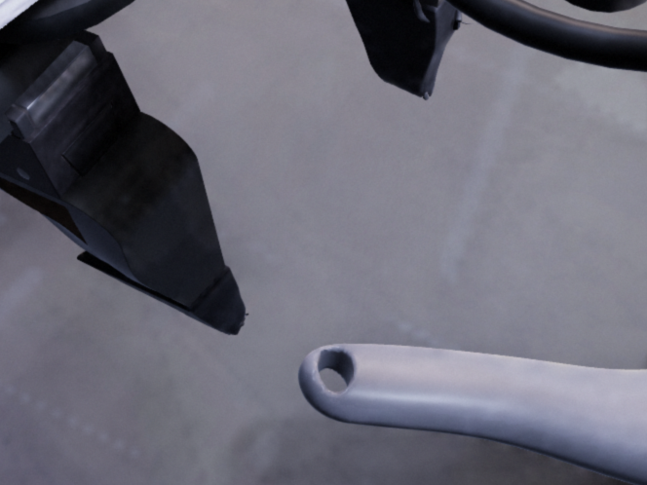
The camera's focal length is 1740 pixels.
From where the picture was taken, point [342, 192] is about 0.459 m away.
Point [298, 291] has a depth from the camera of 0.431 m.
The white pan @ [466, 393] sits 0.362 m from the camera.
Between point [298, 291] and the white pan @ [466, 393], the distance is 0.080 m.
Point [273, 98] is at a depth of 0.484 m.
Seen from the camera, point [273, 301] lies at a depth of 0.427 m.
Point [201, 47] is at a depth of 0.497 m.
In this image, the depth of point [8, 153] is roughly 0.259 m.
